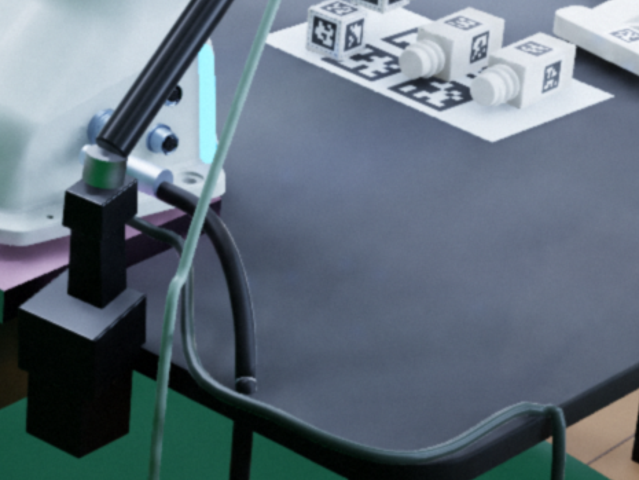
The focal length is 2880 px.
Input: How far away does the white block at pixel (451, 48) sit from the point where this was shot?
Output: 1.90 metres
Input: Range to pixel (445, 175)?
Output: 1.78 metres
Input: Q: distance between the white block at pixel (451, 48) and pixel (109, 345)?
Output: 0.47 metres
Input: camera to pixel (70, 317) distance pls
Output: 1.53 metres
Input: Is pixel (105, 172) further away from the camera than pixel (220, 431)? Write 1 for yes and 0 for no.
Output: 0
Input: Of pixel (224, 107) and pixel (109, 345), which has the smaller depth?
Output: pixel (109, 345)
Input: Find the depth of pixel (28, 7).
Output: 1.62 metres
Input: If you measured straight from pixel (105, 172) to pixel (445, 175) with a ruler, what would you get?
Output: 0.33 metres
